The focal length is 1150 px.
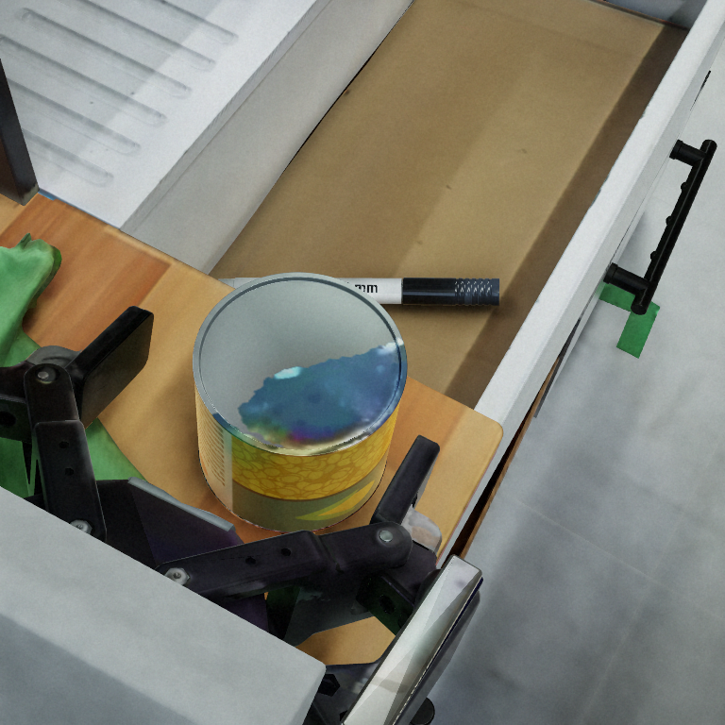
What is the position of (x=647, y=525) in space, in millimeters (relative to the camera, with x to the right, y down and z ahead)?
(254, 145, 1029)

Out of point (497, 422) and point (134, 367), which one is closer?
point (134, 367)

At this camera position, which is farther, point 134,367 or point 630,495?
point 630,495

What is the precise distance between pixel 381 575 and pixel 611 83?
404 mm

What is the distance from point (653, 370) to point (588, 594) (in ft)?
0.805

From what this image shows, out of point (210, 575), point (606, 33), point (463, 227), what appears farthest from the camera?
point (606, 33)

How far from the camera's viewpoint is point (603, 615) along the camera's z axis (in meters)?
0.980

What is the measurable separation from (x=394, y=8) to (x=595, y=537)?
1.821 ft

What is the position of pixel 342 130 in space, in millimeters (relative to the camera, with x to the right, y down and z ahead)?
(-10, -120, 597)

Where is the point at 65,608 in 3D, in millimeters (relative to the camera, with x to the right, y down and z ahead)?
(-39, 32, 150)

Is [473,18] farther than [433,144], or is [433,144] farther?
[473,18]

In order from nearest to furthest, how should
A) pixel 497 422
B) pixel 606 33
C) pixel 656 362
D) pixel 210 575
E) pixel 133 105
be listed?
pixel 210 575, pixel 497 422, pixel 133 105, pixel 606 33, pixel 656 362

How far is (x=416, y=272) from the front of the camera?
54.7cm

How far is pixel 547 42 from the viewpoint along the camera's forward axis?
63.2 centimetres

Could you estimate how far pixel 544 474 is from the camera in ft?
3.431

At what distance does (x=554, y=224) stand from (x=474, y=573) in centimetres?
30.7

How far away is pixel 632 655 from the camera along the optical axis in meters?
0.964

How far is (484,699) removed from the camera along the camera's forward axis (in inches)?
36.74

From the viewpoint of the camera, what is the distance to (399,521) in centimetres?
29.9

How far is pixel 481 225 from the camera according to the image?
0.559m

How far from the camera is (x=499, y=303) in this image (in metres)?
0.532

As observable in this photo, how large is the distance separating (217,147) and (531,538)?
0.614m

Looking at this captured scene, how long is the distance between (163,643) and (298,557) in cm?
12.4
